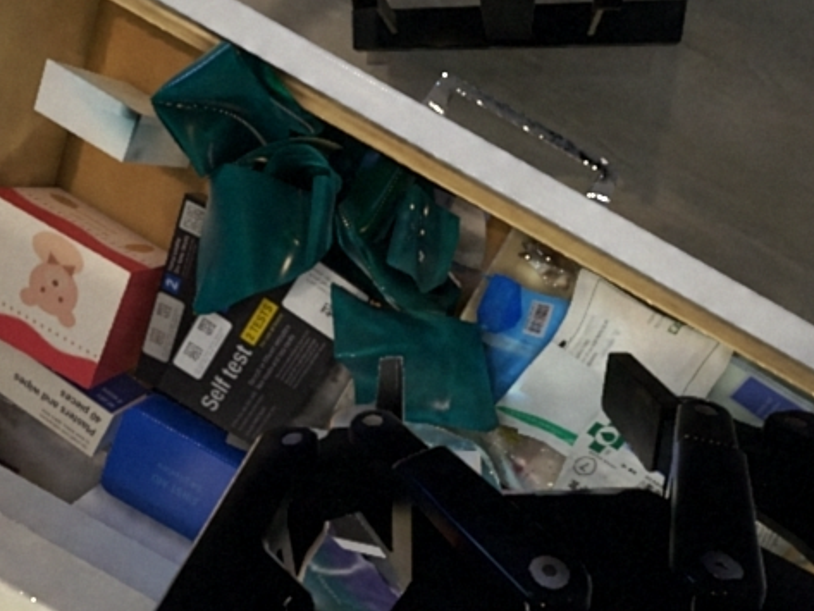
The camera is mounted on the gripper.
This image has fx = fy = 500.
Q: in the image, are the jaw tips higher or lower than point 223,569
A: higher
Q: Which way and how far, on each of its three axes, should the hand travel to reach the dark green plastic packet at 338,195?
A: 8 centimeters left, then 4 centimeters up, then 24 centimeters forward
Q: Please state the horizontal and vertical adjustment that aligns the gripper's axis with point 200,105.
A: 17 centimeters left, then 10 centimeters up
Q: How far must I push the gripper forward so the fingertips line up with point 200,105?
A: 22 centimeters
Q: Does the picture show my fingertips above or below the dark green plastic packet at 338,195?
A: below
